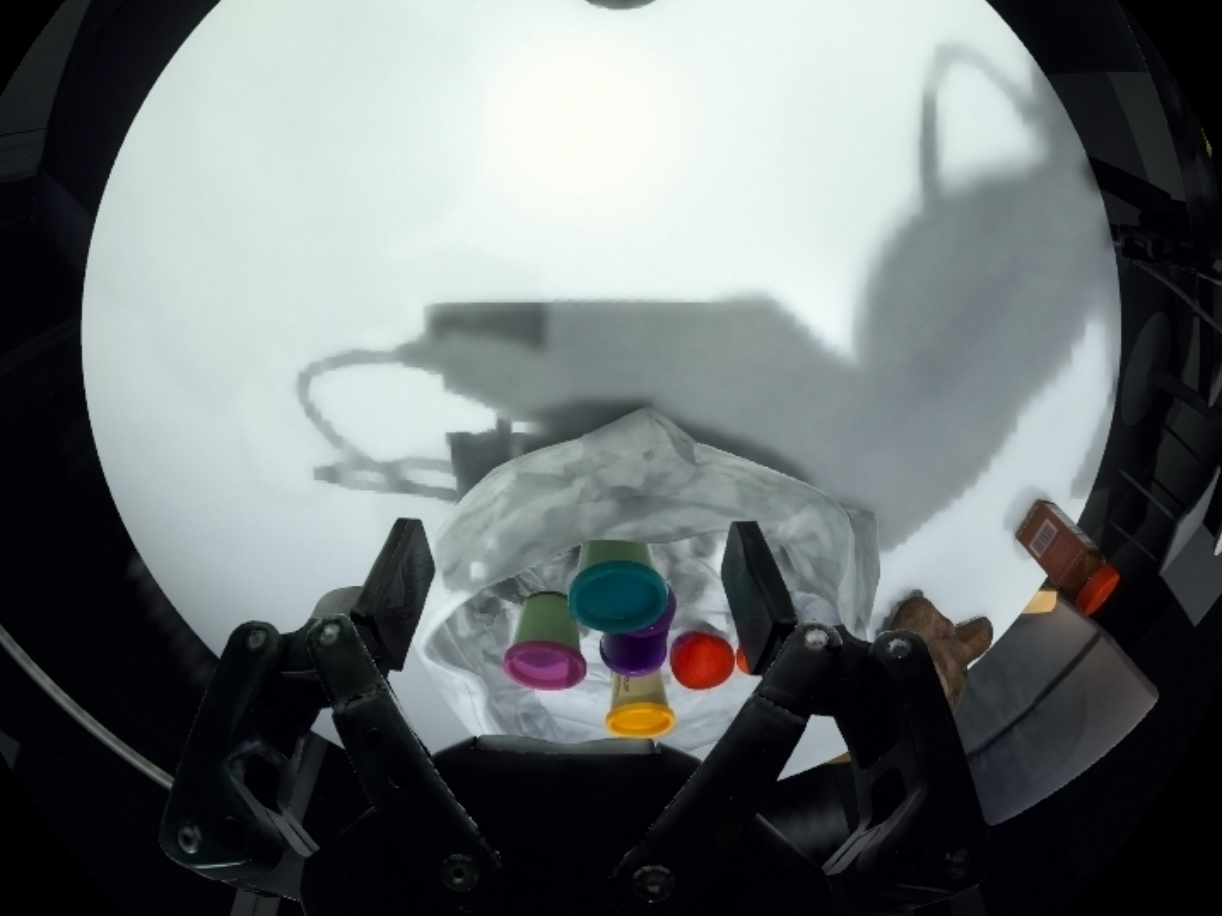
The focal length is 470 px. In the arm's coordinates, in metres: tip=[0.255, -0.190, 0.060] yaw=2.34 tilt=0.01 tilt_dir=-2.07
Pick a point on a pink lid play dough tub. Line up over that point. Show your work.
Pink lid play dough tub: pixel (534, 619)
Spot straight below the gripper: (584, 381)
Error right in the image ~ -0.032 m
Error up in the image ~ -0.141 m
Image right, in the arm's axes = (cos(yaw), sin(yaw)) = (cos(2.34), sin(2.34)) = (-0.696, 0.718)
Image up, in the arm's axes = (-sin(yaw), cos(yaw)) = (-0.718, -0.696)
Move = error right * image right + error up * image up = -0.032 * (-0.696, 0.718) + (-0.141) * (-0.718, -0.696) = (0.124, 0.075) m
New position = tip + move = (0.255, -0.190) + (0.124, 0.075) = (0.379, -0.115) m
Distance to move = sqrt(0.124**2 + 0.075**2) = 0.145 m
Lined up to begin with (within 0.02 m)? 0.145 >= 0.02, so no
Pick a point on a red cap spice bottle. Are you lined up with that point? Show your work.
Red cap spice bottle: pixel (1062, 566)
Spot straight below the gripper: (584, 381)
Error right in the image ~ 0.385 m
Error up in the image ~ -0.120 m
Image right, in the arm's axes = (cos(yaw), sin(yaw)) = (cos(2.34), sin(2.34)) = (-0.696, 0.718)
Image up, in the arm's axes = (-sin(yaw), cos(yaw)) = (-0.718, -0.696)
Move = error right * image right + error up * image up = 0.385 * (-0.696, 0.718) + (-0.120) * (-0.718, -0.696) = (-0.182, 0.360) m
New position = tip + move = (0.255, -0.190) + (-0.182, 0.360) = (0.073, 0.170) m
Distance to move = sqrt((-0.182)**2 + 0.360**2) = 0.403 m
Lined up (within 0.02 m)? 0.403 >= 0.02, so no
